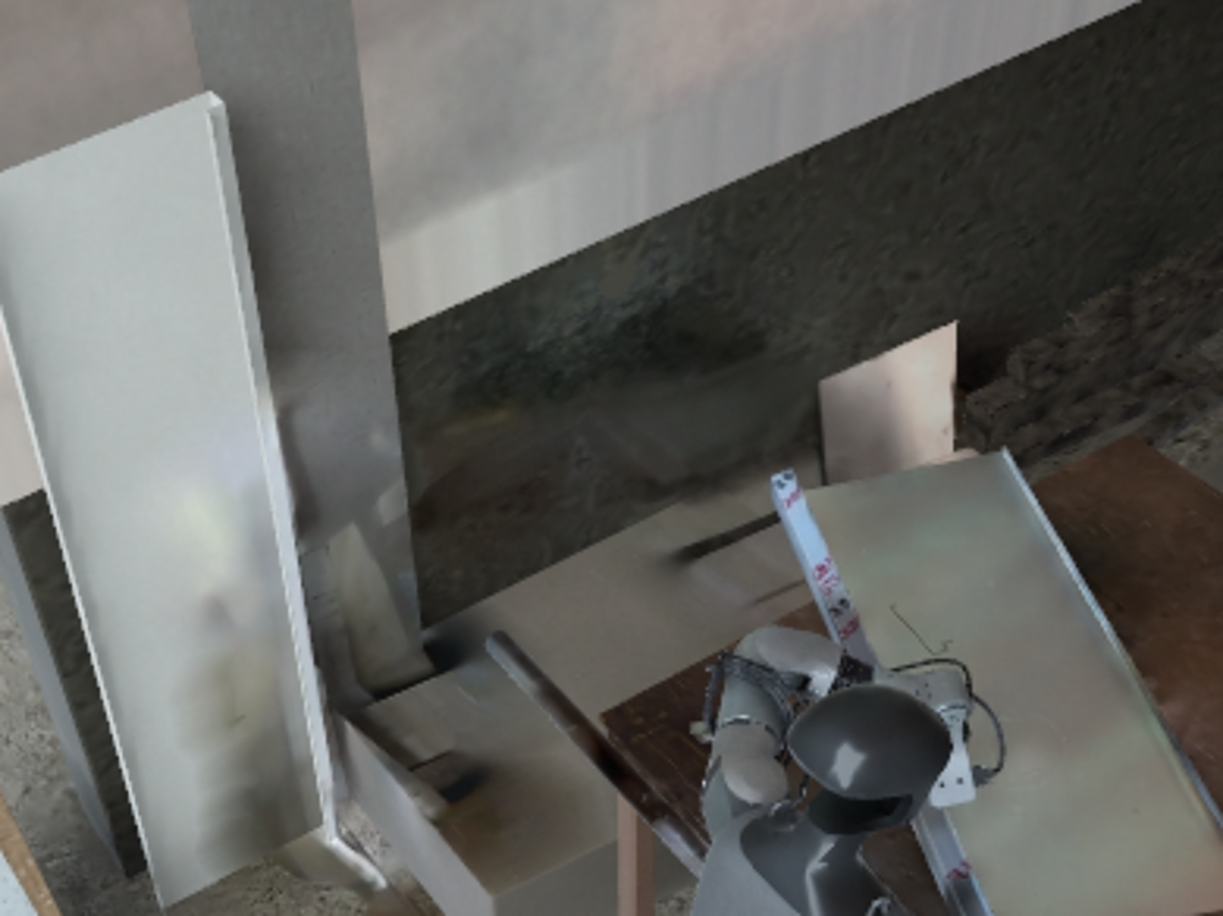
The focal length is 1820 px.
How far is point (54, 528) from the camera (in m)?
2.643
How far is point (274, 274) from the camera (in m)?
2.545
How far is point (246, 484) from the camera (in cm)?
268.5
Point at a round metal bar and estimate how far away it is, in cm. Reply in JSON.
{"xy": [581, 726], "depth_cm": 232.5}
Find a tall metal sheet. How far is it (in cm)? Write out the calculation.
Location: (161, 503)
Endpoints: (59, 538), (284, 476)
Apparent span = sqrt((284 - 59)^2 + (538 - 476)^2) = 233 px
Physical span: about 33.9 cm
Depth = focal length * physical span / apparent span = 1820 * 33.9 / 233 = 264.8 cm
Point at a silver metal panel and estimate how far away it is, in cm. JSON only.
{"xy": [1099, 814], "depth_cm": 213.5}
